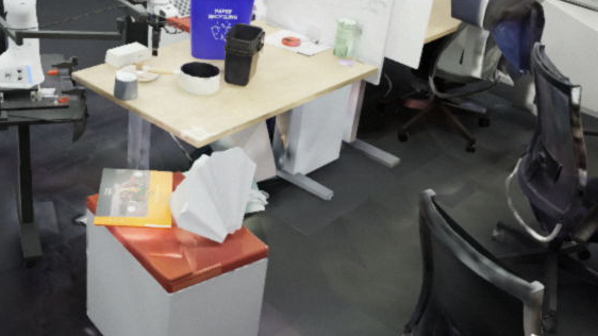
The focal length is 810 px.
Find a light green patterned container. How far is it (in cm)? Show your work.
Location: (345, 34)
Edges: (341, 58), (347, 18)
Apparent size = √((347 - 341)² + (58 - 18)²) = 40 px
Actual size ≈ 18.5 cm
Distance = focal length × actual size / apparent size = 810 × 18.5 / 40 = 374.6 cm
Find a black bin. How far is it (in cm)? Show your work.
Location: (253, 34)
Edges: (226, 34), (263, 41)
Apparent size = √((263 - 226)² + (41 - 34)²) = 38 px
Actual size ≈ 15.7 cm
Distance = focal length × actual size / apparent size = 810 × 15.7 / 38 = 334.7 cm
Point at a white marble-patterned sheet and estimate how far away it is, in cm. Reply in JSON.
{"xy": [311, 47], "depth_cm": 380.6}
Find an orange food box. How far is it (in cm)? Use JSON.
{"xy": [128, 204], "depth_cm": 275.0}
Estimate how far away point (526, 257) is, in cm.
357.1
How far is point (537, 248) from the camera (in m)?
3.639
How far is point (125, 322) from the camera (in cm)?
283.0
